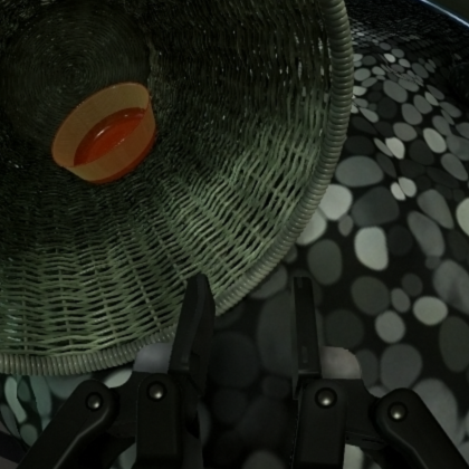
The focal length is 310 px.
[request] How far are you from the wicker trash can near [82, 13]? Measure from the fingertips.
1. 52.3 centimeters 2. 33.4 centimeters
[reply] 2.
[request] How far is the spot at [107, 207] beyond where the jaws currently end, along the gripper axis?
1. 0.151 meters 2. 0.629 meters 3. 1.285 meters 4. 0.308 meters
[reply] 1.
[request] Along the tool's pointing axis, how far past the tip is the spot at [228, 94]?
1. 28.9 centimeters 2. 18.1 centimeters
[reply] 2.
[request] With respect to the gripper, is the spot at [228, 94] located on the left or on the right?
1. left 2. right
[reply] 1.
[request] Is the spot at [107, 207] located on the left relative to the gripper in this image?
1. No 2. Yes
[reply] 2.
